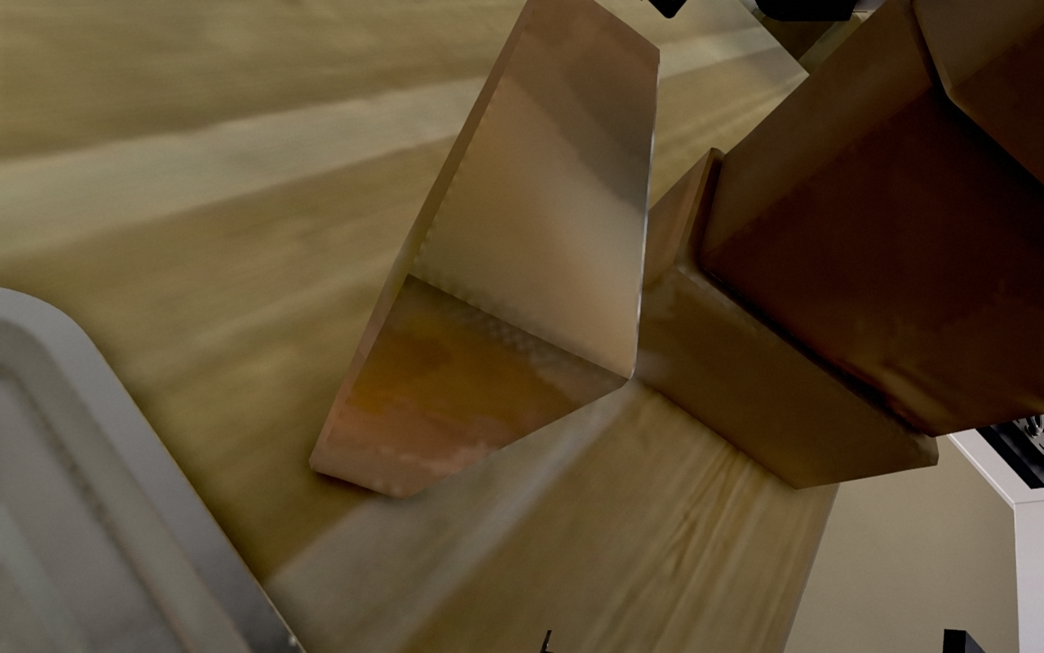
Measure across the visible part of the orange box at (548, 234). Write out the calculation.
Actual size ≈ 14.1 cm
Edge pixels: (444, 478), (636, 31)
Apparent size = √((636 - 444)² + (478 - 31)²) = 486 px
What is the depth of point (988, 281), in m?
0.171
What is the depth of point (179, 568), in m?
0.137
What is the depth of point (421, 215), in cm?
7.2
